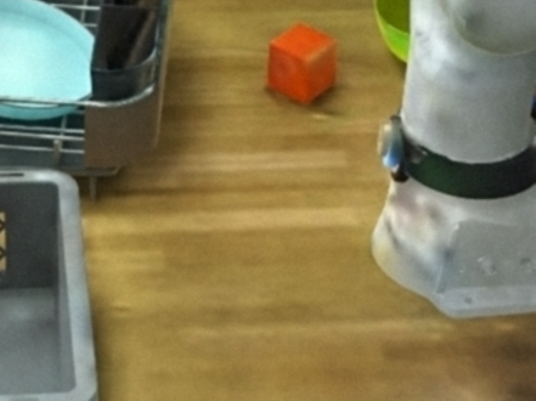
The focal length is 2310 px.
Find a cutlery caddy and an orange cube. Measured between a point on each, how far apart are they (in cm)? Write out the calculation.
Cutlery caddy: pixel (115, 55), depth ≈ 216.6 cm
Orange cube: pixel (290, 75), depth ≈ 227.3 cm
Difference in the image plane ≈ 17.0 cm
Depth difference = 227.3 - 216.6 = 10.7 cm
Distance = √(difference in the image plane² + depth difference²) = √(17.0² + 10.7²) = 20.1 cm
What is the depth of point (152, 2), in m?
2.244
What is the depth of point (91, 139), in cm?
208.2
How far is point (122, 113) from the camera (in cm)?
206.9
